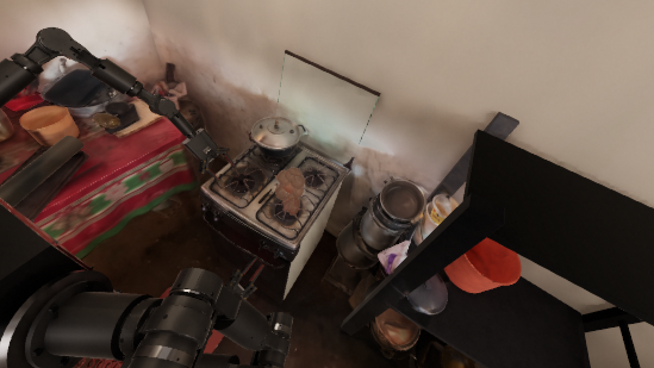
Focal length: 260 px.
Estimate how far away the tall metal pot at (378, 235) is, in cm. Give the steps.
Physical size ≈ 21.7 cm
Opposite edges: (364, 213), (397, 240)
Size in the image = √((397 − 364)² + (240 − 213)²) = 43 px
Depth = focal length × physical size ÷ size in the image = 260 × 21.7 ÷ 43 = 131.2 cm
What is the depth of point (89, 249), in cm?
134.7
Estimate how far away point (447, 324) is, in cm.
110.6
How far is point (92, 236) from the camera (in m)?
1.321
